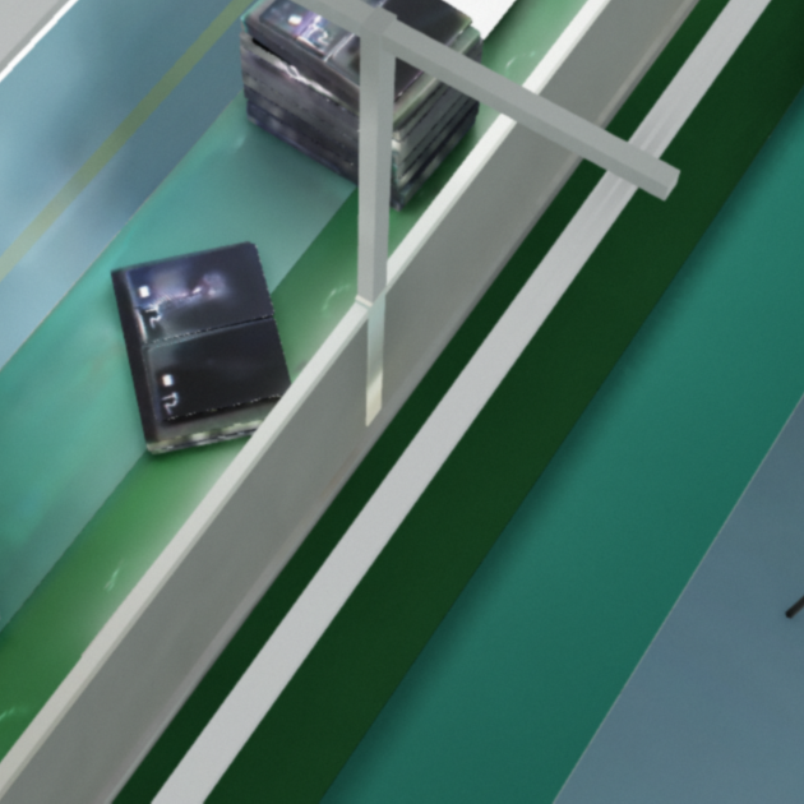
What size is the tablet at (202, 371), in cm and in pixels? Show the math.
Real size ≈ 25.5 cm
Edge pixels: (149, 383), (284, 355)
Apparent size = √((284 - 149)² + (383 - 355)²) = 138 px
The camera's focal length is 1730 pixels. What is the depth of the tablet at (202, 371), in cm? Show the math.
Distance = focal length · real size / apparent size = 1730 · 25.5 / 138 = 319.7 cm
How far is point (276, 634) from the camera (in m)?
1.841
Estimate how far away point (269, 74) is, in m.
3.343
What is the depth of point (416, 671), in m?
3.018
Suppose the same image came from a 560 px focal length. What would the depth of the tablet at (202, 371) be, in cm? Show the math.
Distance = focal length · real size / apparent size = 560 · 25.5 / 138 = 103.5 cm
